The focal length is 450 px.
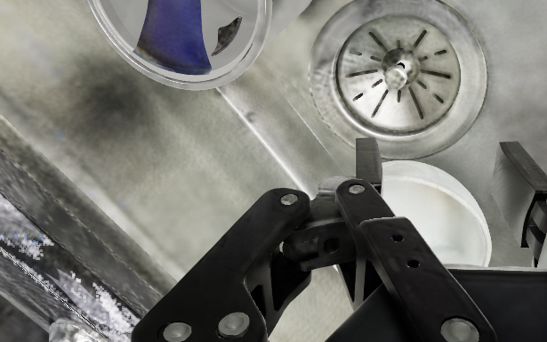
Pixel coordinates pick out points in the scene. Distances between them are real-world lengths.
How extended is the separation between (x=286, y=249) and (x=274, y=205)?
19 millimetres

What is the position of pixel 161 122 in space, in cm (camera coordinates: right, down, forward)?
(-7.1, -3.1, 30.2)

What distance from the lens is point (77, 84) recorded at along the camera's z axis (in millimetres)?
276

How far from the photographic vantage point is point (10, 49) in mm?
259

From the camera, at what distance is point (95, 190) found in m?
0.264

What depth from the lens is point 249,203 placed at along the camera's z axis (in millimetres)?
327

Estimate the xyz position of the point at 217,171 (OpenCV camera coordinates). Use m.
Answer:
(-0.037, 0.000, 0.318)

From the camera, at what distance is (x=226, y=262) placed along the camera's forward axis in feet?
0.321

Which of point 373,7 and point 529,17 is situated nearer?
point 529,17

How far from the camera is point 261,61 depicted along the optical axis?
12.73 inches

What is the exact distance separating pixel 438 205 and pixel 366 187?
0.228 metres

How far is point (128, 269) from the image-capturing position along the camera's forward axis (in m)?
0.254

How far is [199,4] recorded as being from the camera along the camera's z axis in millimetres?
205

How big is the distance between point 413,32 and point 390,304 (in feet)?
0.809

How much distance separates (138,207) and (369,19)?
0.602ft

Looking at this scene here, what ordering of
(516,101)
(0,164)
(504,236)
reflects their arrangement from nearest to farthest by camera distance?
(0,164) < (516,101) < (504,236)

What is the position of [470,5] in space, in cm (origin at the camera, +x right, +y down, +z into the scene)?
(11.6, -9.6, 25.0)

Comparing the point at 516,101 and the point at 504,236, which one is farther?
the point at 504,236

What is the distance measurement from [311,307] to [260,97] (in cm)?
16.2

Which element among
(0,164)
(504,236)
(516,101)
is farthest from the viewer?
(504,236)

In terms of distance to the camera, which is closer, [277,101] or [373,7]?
[373,7]

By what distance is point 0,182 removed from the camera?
24.8 centimetres

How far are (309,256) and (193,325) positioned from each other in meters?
0.049
